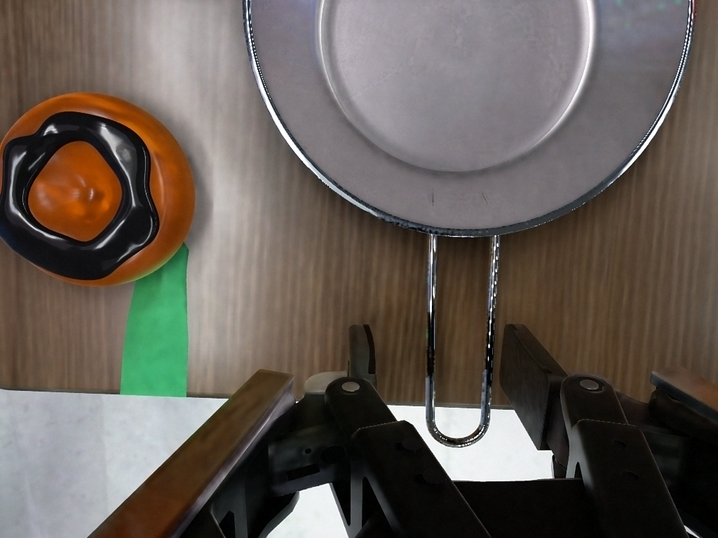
[request] For this image, determine the depth of the steel pan @ (509, 150). Give it in millimetres. Digits only.
[reply] 181
[request] farther from camera: the spot at (232, 438) than the spot at (76, 373)?
[reply] no
[request] Is the distance from the camera to the spot at (353, 220) greater than the distance to the spot at (322, 445)?
[reply] yes
[request] Now determine: the spot at (658, 171) or the spot at (69, 255), which is farther from the camera?
[reply] spot at (658, 171)
[request] Estimate the distance that separates the spot at (69, 255) and the steel pan @ (509, 150). Give it in millimetres. Digits only.
[reply] 147
[request] The spot at (405, 239) closer than 500 mm to the lens?
[reply] yes
[request] How far is the spot at (76, 373) from the spot at (232, 438)? Give it in millimetres. Digits only.
[reply] 122
